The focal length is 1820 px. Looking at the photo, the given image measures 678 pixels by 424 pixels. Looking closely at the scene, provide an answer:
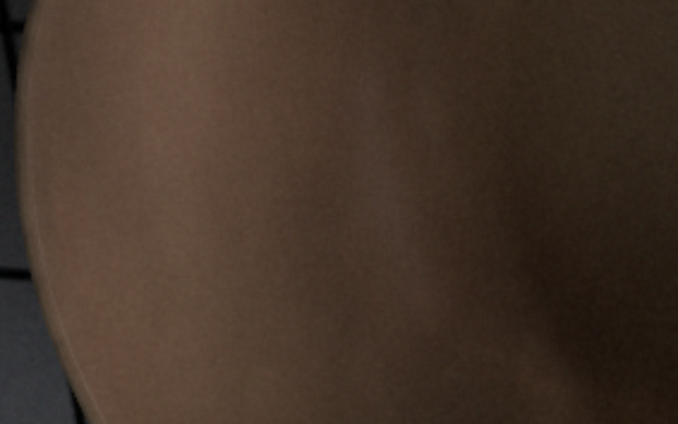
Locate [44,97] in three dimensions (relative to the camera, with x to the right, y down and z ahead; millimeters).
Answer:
(-31, -12, 191)

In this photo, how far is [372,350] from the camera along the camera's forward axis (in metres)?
0.227

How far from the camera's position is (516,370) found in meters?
0.230

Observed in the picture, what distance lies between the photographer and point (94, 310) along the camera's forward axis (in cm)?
20.4

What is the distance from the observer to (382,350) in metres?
0.228

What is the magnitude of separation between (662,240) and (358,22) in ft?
0.150

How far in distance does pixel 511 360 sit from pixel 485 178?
0.023 m

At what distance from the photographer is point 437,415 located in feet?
0.744

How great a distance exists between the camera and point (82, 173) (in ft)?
0.659

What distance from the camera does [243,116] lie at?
0.218 m

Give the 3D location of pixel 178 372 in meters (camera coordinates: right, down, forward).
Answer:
(-0.019, 0.019, 0.212)

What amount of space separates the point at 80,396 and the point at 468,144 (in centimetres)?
6.0

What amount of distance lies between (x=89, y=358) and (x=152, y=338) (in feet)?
0.035

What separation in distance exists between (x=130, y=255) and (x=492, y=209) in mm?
49

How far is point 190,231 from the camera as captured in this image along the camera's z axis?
0.216 meters

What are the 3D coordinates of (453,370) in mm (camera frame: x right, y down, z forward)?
(14, 20, 229)

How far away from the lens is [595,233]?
22.7cm
